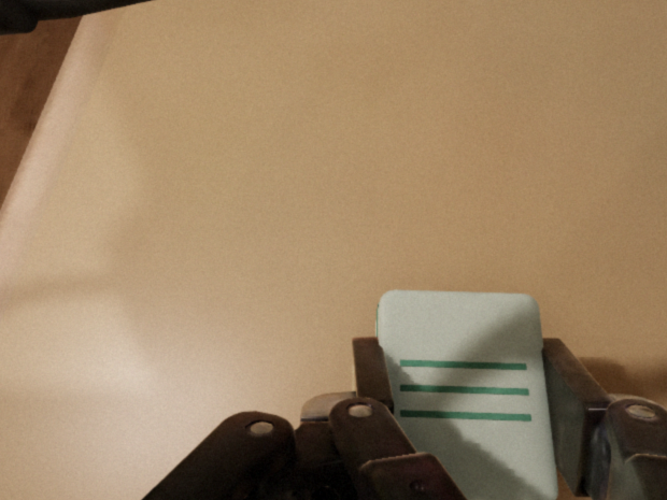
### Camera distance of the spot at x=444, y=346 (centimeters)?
15.6 cm.

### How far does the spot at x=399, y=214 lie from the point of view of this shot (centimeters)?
Somewhere near 23.8 cm.

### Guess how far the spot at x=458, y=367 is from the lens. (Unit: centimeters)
I'd say 15.4 cm.

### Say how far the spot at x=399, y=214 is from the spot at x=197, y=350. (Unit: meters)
Just about 0.089 m.

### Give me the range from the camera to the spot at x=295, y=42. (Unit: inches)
The spot at x=295, y=42 sits about 11.0 in away.

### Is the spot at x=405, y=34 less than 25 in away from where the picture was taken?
Yes.

